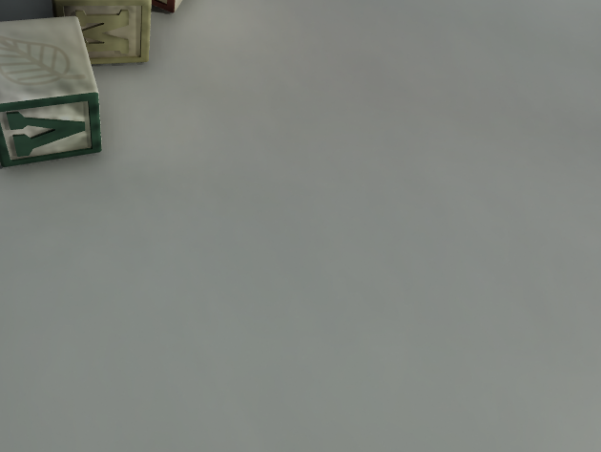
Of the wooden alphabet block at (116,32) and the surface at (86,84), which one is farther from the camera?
wooden alphabet block at (116,32)
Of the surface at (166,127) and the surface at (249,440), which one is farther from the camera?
surface at (166,127)
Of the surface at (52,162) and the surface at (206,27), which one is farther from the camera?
surface at (206,27)
